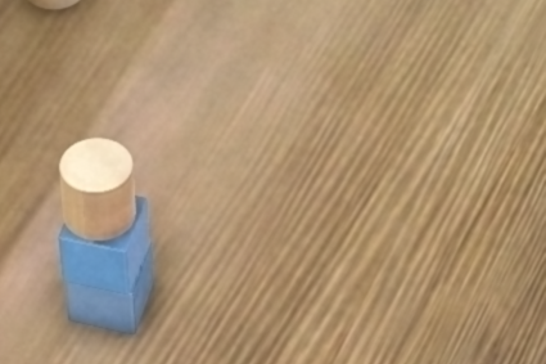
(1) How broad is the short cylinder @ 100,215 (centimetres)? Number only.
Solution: 2.8
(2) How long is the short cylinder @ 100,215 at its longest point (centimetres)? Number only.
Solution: 4.0
